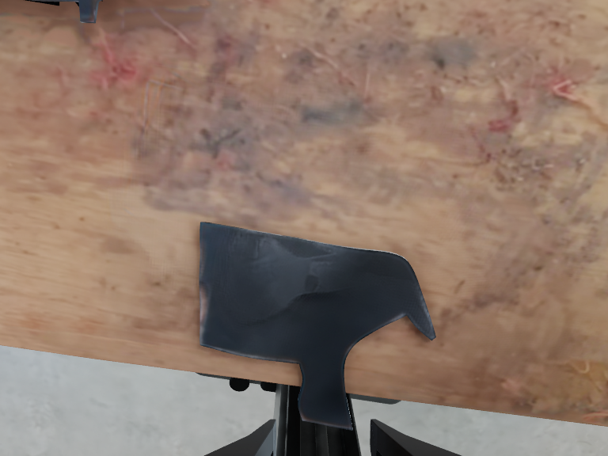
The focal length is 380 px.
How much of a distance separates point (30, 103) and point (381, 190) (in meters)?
0.147

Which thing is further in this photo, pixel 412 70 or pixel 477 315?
pixel 477 315

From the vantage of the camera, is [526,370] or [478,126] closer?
[478,126]

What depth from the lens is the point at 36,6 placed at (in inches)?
5.63

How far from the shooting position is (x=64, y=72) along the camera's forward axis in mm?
149

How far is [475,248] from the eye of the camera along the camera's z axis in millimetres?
169

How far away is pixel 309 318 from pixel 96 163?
0.114 m

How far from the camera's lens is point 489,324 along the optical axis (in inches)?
7.02

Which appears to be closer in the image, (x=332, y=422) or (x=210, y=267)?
(x=210, y=267)

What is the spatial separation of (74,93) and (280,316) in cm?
12.6

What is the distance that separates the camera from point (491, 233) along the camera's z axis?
16.7cm

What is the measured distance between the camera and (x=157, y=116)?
6.04 inches

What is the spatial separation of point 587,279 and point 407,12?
142mm

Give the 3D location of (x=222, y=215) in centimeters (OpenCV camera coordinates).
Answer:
(-3.5, -0.5, 16.4)

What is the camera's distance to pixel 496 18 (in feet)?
0.477

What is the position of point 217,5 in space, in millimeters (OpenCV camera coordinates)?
(-33, -84, 143)

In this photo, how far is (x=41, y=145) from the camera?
0.156 m
